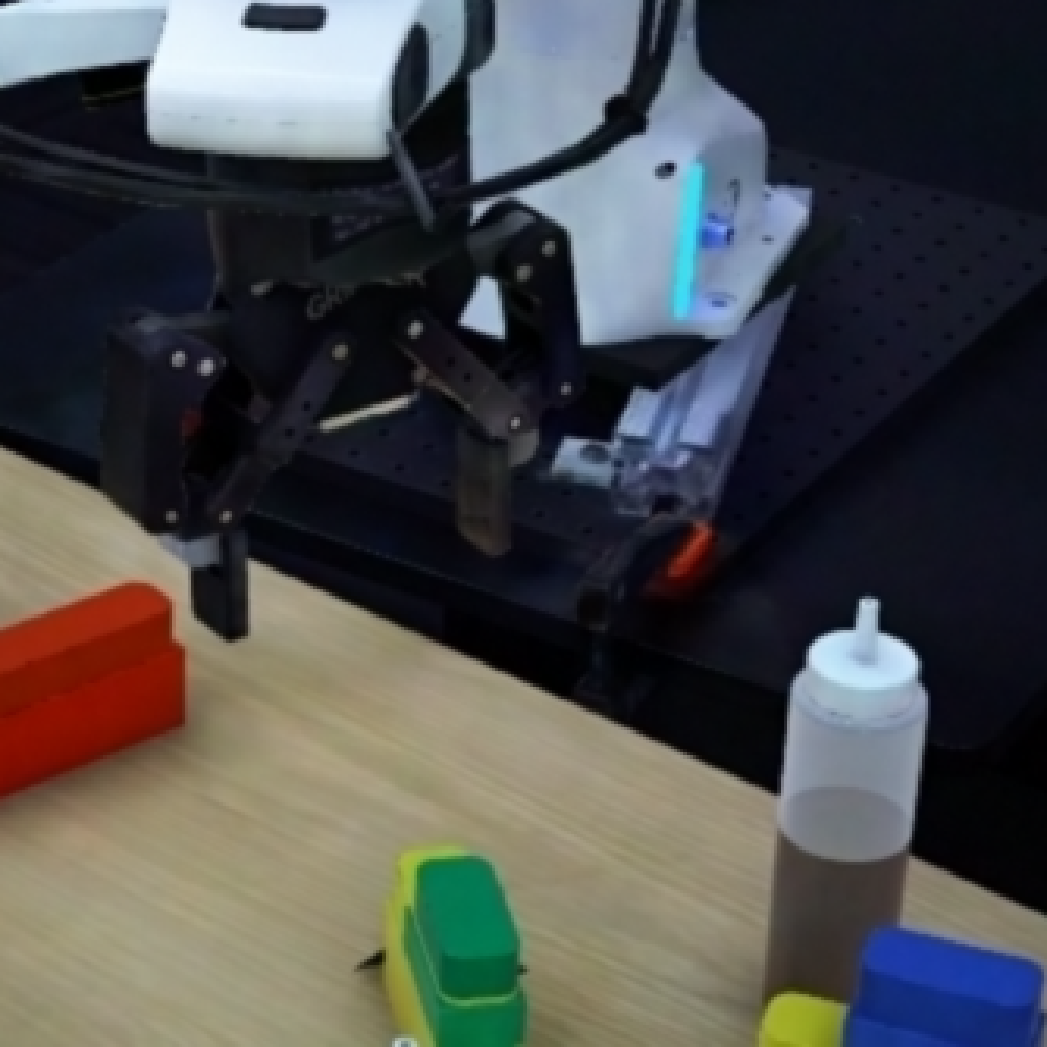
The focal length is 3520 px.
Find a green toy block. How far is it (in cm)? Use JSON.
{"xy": [465, 891], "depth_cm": 123.7}
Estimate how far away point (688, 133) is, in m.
1.650
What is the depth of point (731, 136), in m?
1.697
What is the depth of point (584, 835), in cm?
140.7
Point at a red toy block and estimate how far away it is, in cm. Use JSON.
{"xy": [120, 656], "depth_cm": 142.9}
